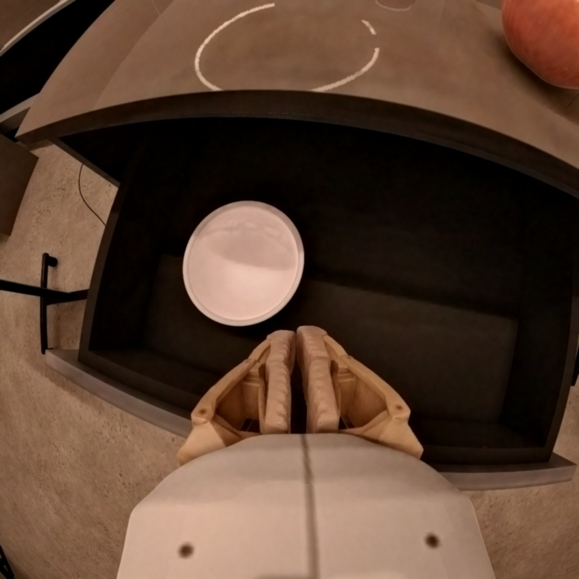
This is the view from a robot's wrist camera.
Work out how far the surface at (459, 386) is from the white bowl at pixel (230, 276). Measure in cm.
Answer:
30.8 cm
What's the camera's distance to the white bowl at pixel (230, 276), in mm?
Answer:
335 mm
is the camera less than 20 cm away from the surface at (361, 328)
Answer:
No
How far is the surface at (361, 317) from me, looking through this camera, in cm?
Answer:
32.2 cm
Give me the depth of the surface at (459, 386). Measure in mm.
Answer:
294 mm
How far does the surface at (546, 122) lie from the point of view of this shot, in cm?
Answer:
9.2 cm
